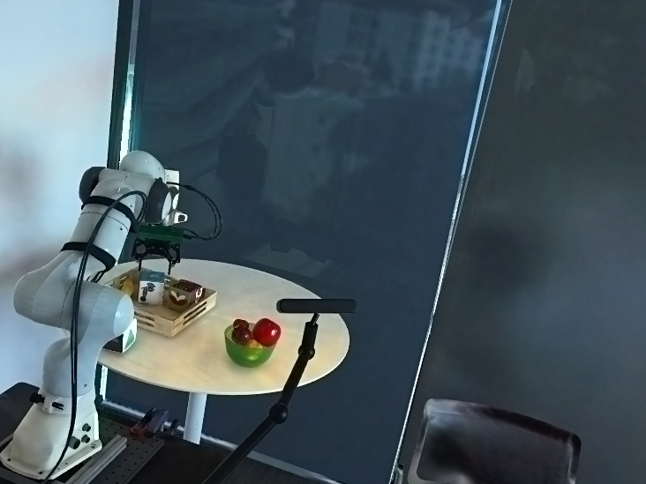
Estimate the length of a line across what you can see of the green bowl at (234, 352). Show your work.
Actual size ≈ 13.3 cm
Edge pixels: (225, 340), (269, 358)
Size in pixels = √((269 − 225)² + (358 − 340)²) = 48 px
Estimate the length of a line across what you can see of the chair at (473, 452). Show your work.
Actual size ≈ 46.2 cm
Edge pixels: (417, 438), (575, 479)
Size in pixels = √((575 − 417)² + (479 − 438)²) = 163 px
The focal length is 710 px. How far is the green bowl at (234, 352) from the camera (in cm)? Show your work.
Distance = focal length × actual size / size in pixels = 710 × 13.3 / 48 = 196.7 cm
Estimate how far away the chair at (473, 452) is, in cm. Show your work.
Distance = focal length × actual size / size in pixels = 710 × 46.2 / 163 = 201.2 cm
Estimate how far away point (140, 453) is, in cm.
166.5
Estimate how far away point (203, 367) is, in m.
1.97
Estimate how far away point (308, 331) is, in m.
1.51
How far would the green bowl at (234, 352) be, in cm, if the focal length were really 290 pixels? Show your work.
Distance = focal length × actual size / size in pixels = 290 × 13.3 / 48 = 80.4 cm
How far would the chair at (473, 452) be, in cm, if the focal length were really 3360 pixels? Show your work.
Distance = focal length × actual size / size in pixels = 3360 × 46.2 / 163 = 952.3 cm
